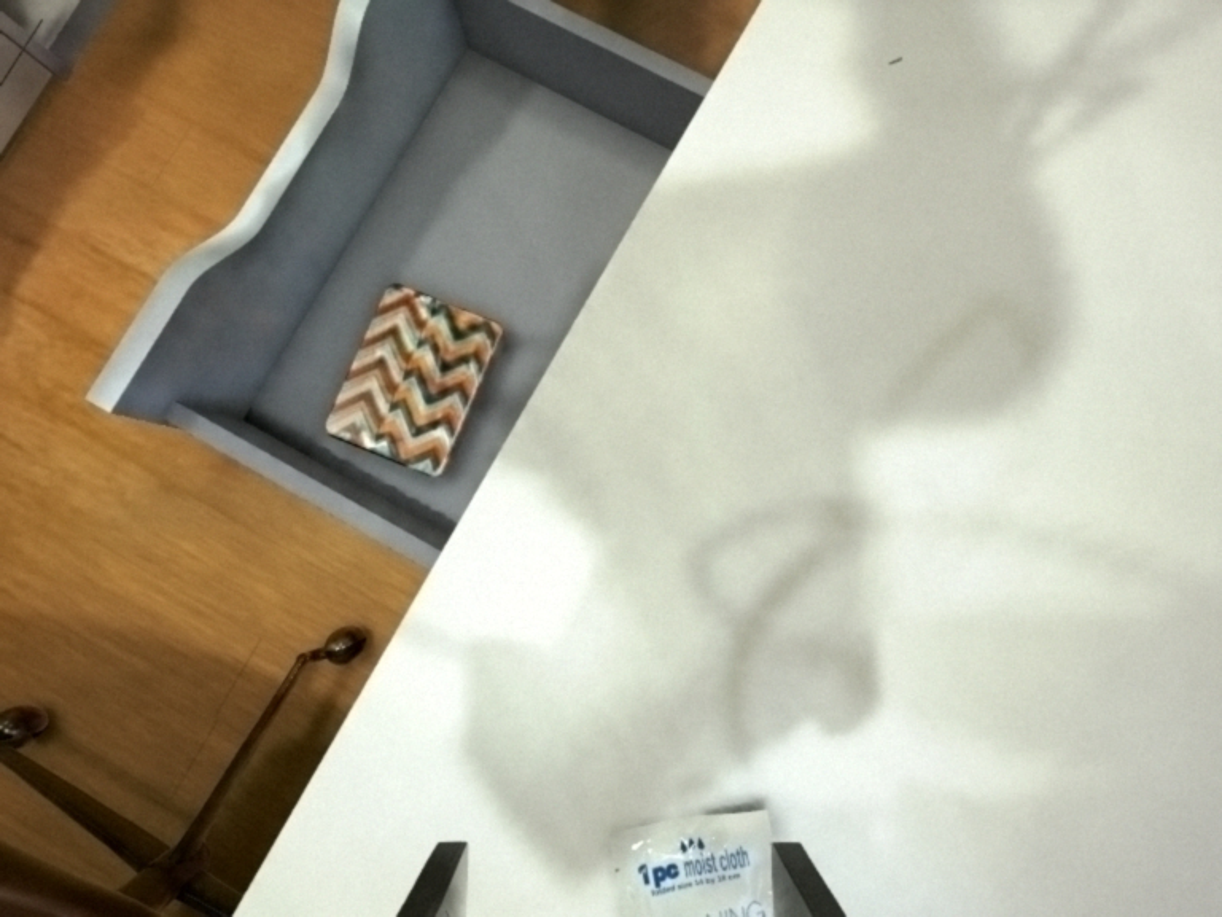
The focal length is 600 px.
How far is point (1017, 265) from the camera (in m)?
0.246
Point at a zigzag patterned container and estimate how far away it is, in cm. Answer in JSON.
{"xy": [439, 374], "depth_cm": 37.5}
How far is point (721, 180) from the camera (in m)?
0.251
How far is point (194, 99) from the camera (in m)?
1.073
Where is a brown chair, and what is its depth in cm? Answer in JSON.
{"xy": [159, 879], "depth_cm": 77.9}
